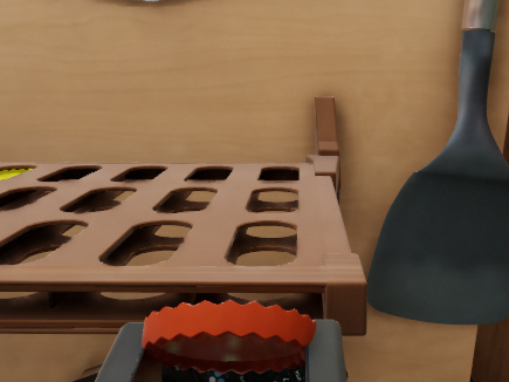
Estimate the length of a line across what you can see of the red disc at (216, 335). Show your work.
Physical size: about 3.0 cm
Opposite edges: (142, 332), (311, 341)
Size in the image = sqrt((311 - 142)^2 + (341 - 332)^2) = 169 px
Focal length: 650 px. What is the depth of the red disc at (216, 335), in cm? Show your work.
Depth = focal length * physical size / size in the image = 650 * 3.0 / 169 = 11.5 cm
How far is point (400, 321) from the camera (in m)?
0.40
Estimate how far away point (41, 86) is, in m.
0.40
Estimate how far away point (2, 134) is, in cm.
39.8
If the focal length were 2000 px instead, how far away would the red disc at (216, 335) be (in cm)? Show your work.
Depth = focal length * physical size / size in the image = 2000 * 3.0 / 169 = 35.5 cm
